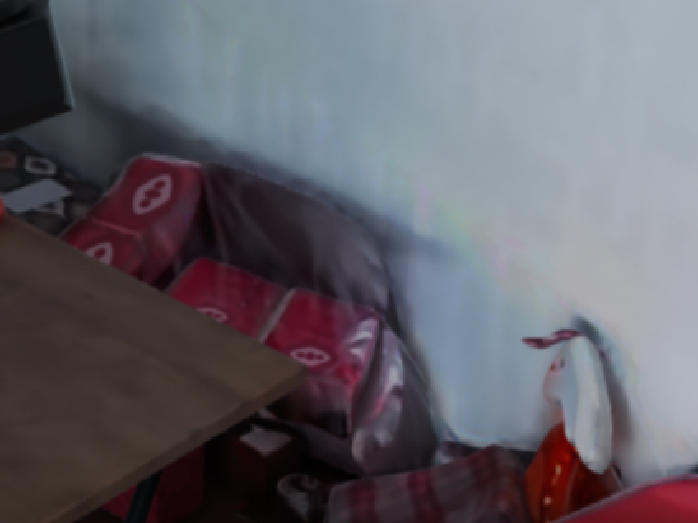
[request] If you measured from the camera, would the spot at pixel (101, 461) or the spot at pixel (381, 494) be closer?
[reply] The spot at pixel (101, 461) sits closer.
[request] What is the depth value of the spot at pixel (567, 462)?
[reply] Looks like 9.8 ft.
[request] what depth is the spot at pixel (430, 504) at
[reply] The camera is 10.1 ft from the spot at pixel (430, 504).
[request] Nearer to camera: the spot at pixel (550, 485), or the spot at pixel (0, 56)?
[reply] It looks like the spot at pixel (0, 56) is nearer.
